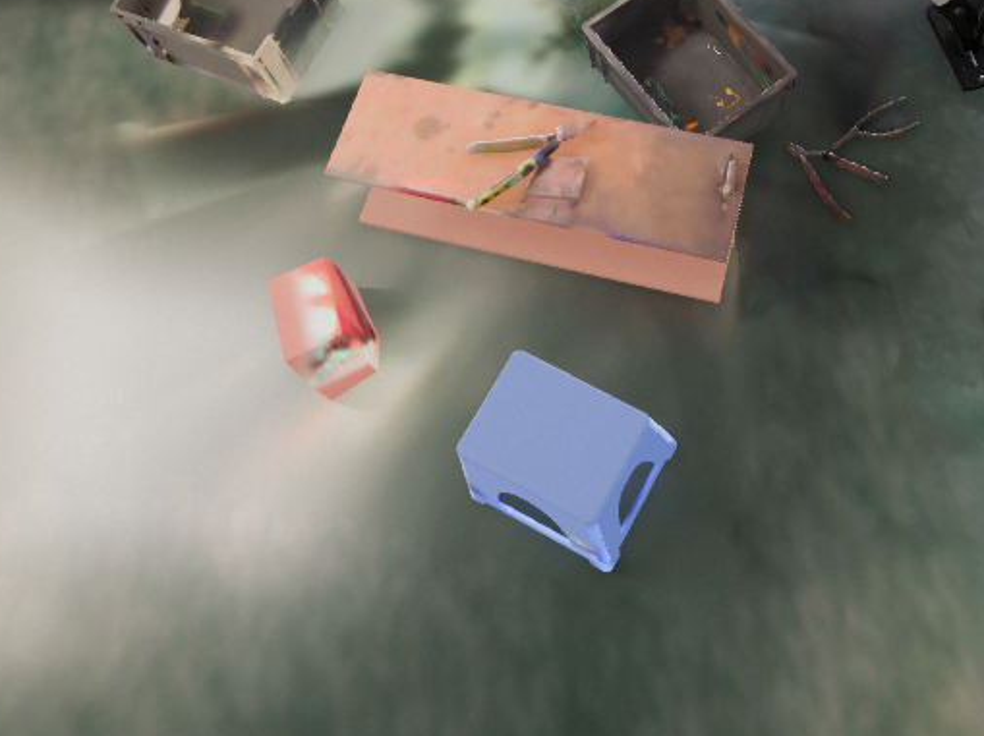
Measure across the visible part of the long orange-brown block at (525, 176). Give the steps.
True span: about 69.3 cm
Edge pixels: (340, 136), (736, 223)
Span in pixels = sqrt((736 - 340)^2 + (223 - 136)^2) = 405 px
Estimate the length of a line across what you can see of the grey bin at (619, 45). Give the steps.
True span: about 26.2 cm
Edge pixels: (636, 114), (742, 15)
Span in pixels = sqrt((742 - 636)^2 + (114 - 15)^2) = 145 px
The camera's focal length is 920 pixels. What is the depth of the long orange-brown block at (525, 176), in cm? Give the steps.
Distance = focal length * true span / span in pixels = 920 * 69.3 / 405 = 157.4 cm
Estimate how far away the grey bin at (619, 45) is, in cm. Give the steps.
Distance = focal length * true span / span in pixels = 920 * 26.2 / 145 = 166.2 cm
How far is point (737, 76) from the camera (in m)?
1.770
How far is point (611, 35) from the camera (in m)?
1.765
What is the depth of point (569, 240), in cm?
167.0
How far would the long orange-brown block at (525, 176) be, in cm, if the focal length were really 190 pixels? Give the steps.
Distance = focal length * true span / span in pixels = 190 * 69.3 / 405 = 32.5 cm
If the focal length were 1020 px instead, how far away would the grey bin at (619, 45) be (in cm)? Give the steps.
Distance = focal length * true span / span in pixels = 1020 * 26.2 / 145 = 184.3 cm
